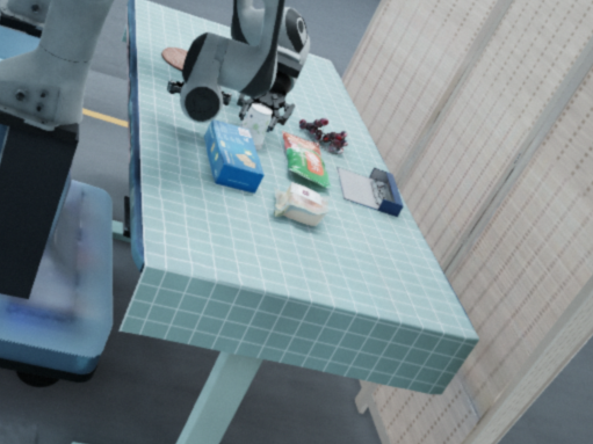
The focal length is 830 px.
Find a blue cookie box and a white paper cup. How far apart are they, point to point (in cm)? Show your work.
Blue cookie box: at (244, 165), depth ~ 176.8 cm
White paper cup: at (259, 111), depth ~ 192.4 cm
Difference across the image ~ 13.9 cm
Depth difference = 192.4 - 176.8 = 15.6 cm
Straight-line distance = sqrt(difference across the image**2 + depth difference**2) = sqrt(13.9**2 + 15.6**2) = 20.9 cm
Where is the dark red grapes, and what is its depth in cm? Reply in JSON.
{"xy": [337, 146], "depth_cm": 211.6}
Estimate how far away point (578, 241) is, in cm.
185.9
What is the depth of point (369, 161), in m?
2.162
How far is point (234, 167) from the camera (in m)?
1.745
